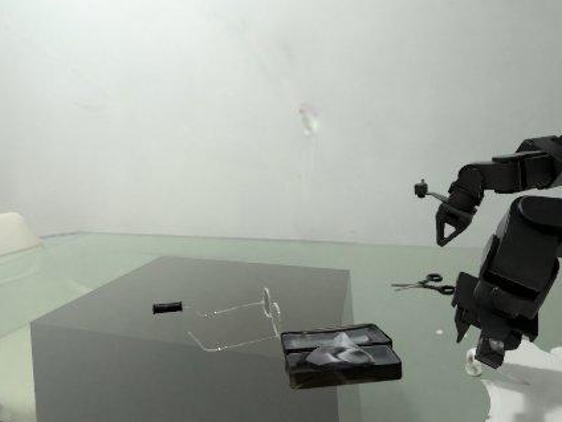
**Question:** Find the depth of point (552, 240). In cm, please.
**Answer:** approx. 54.9 cm

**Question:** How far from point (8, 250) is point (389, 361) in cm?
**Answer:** approx. 148.4 cm

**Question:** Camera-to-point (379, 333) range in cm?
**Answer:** approx. 76.8 cm

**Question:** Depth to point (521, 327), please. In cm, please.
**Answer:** approx. 59.3 cm

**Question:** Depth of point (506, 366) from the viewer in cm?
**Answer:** approx. 69.0 cm

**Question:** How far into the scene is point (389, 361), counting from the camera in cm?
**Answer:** approx. 71.5 cm

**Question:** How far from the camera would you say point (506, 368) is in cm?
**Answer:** approx. 68.7 cm

